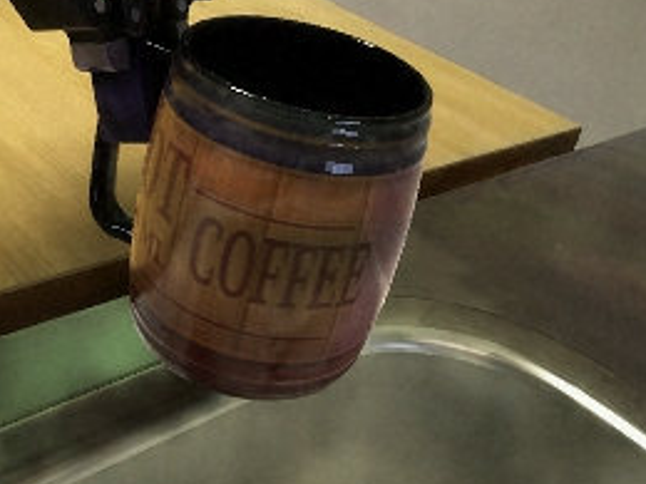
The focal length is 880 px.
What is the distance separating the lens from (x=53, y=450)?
0.980 feet

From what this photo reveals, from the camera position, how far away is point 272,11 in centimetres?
74.9

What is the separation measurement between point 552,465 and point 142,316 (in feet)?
0.678

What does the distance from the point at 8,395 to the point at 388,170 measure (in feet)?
0.529

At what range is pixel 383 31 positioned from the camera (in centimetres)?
76.8

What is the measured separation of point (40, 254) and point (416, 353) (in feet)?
0.560

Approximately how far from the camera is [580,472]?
0.400m

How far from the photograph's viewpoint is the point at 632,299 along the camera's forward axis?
0.477 metres

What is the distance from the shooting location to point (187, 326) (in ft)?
0.938

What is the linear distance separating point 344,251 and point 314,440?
161 mm

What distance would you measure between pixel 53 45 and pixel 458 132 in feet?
0.925

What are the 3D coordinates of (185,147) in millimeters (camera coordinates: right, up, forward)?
(-42, 29, 264)

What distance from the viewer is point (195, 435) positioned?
0.337 meters

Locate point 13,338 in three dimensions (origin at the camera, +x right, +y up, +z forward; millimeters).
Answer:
(-120, -37, 342)

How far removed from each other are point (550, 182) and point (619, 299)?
0.127m

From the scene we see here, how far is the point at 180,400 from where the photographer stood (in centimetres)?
33.2

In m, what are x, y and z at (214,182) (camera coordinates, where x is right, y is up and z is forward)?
(-0.032, 0.018, 0.260)

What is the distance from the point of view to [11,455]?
0.960ft
